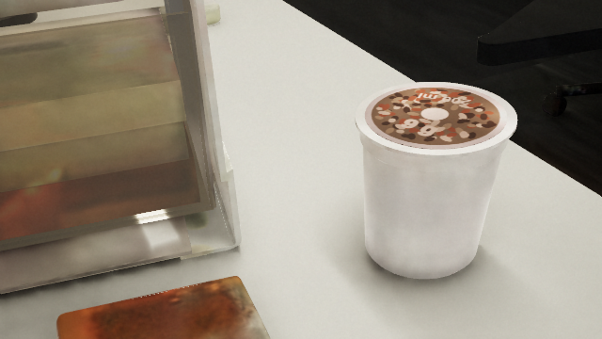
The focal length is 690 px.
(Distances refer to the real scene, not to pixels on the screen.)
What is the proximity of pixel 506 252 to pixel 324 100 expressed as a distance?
0.426ft

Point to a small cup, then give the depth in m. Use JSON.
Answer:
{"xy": [435, 137], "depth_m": 0.190}

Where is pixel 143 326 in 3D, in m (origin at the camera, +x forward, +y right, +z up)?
(0.178, -0.041, -0.040)

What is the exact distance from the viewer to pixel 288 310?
7.90 inches

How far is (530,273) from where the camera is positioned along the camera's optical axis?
0.209 m

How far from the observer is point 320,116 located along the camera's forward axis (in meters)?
0.307

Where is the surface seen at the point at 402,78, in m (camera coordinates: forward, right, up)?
(0.338, 0.049, 0.044)

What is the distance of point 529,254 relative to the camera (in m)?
0.217

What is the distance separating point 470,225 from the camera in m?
0.202

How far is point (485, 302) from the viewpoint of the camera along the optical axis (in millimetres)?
199

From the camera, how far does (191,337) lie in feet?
0.570

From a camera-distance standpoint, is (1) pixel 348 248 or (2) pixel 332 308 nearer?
(2) pixel 332 308

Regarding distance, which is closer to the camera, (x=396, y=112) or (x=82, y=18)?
(x=396, y=112)

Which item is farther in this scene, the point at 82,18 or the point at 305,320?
the point at 82,18

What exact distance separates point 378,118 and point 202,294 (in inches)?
2.78

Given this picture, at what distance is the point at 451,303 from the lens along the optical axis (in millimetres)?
200

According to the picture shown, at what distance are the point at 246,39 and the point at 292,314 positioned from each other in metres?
0.231

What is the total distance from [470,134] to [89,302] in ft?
0.400
